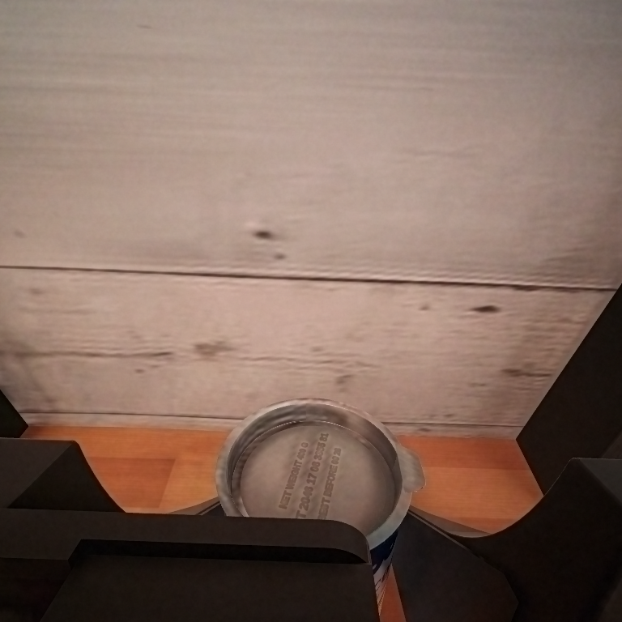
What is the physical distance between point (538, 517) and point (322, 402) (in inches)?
3.79

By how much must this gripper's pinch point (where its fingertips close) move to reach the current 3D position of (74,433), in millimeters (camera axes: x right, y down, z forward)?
(-150, -2, 75)

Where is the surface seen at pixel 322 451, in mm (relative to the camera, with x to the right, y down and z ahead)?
(4, 54, 132)

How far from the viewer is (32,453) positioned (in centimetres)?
4.5

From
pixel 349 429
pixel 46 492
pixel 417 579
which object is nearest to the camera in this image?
pixel 46 492

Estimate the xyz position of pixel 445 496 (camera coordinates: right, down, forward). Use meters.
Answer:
(0.076, 0.106, 0.196)

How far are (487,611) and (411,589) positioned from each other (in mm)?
51

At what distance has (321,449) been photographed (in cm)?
13.3

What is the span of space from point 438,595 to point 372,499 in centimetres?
3.1

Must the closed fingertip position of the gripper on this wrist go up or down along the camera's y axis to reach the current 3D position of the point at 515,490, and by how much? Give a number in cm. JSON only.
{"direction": "down", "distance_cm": 2.4}

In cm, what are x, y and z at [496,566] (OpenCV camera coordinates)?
(3.5, 4.8, 6.5)

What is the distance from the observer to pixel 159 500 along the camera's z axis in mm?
190

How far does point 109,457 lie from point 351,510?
0.554ft

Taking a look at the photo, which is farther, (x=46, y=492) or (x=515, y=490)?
(x=515, y=490)

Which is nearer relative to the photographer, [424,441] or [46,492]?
[46,492]

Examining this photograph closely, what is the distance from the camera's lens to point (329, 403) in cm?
14.5

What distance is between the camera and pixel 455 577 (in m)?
0.08

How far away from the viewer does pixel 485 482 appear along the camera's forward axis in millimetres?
204

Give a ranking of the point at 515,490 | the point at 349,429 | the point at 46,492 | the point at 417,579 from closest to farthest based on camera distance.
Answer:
the point at 46,492 → the point at 417,579 → the point at 349,429 → the point at 515,490

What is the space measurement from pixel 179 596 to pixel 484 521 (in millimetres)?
208

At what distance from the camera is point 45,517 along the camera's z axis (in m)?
0.04

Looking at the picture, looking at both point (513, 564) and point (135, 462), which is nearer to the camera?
point (513, 564)

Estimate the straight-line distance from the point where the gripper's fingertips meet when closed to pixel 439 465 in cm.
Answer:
10.4

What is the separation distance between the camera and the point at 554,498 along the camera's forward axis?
51mm

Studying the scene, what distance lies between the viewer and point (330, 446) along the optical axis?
0.13 m

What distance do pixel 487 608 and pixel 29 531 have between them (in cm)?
7.8

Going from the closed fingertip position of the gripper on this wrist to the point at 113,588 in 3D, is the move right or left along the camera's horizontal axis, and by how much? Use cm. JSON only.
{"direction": "left", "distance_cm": 1.7}
